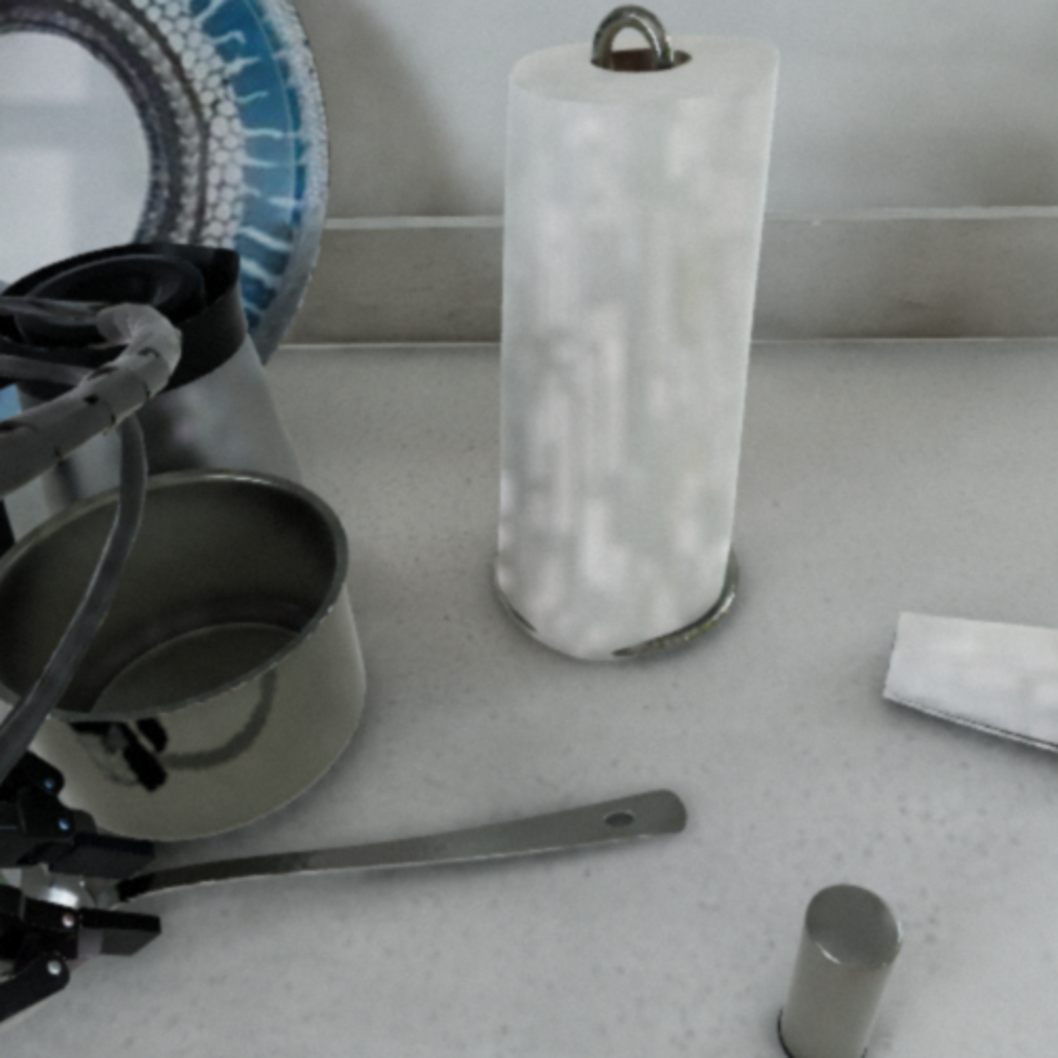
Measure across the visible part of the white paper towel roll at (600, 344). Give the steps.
Actual size ≈ 11.7 cm
Edge pixels: (502, 340), (748, 352)
Size in pixels = √((748 − 502)² + (352 − 340)²) = 246 px
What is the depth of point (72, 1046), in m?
0.402
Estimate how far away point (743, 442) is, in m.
0.707
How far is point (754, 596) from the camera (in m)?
0.584
